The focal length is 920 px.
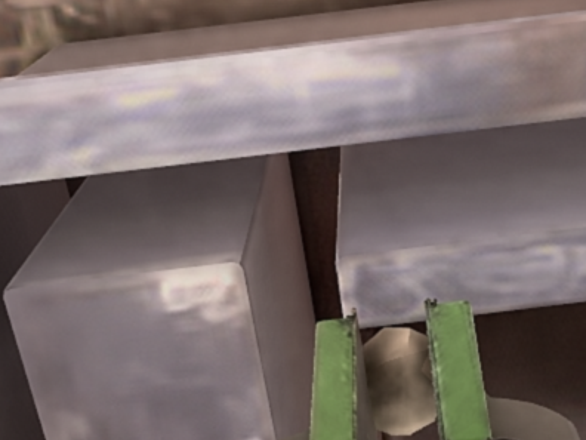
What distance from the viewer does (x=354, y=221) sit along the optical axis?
19.8 cm

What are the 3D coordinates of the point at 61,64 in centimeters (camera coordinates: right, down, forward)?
(-6.5, -4.4, 26.5)

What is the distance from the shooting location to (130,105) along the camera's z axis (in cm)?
17.3

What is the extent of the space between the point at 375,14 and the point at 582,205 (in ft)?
0.358

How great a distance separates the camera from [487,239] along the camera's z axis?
181 millimetres

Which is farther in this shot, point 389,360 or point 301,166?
point 301,166

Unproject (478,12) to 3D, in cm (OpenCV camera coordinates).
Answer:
(5.2, -5.9, 25.4)

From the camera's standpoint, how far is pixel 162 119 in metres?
0.174

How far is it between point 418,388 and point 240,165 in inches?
3.74

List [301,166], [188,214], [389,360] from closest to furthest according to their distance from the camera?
[389,360] < [188,214] < [301,166]

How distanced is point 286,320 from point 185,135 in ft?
0.247

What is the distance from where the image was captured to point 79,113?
0.175 metres

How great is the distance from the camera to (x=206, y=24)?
0.291 meters

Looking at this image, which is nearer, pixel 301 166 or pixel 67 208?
pixel 67 208

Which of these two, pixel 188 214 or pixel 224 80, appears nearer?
pixel 224 80

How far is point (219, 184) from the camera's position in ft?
0.735

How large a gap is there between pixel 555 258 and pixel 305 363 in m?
0.101

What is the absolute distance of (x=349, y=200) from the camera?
20.8 cm

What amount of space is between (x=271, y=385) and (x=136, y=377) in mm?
28

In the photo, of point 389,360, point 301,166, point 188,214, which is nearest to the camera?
point 389,360

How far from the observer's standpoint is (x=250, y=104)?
0.172 metres

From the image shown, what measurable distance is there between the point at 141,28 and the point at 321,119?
138mm

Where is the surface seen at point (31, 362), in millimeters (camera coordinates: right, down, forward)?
(-53, 29, 197)
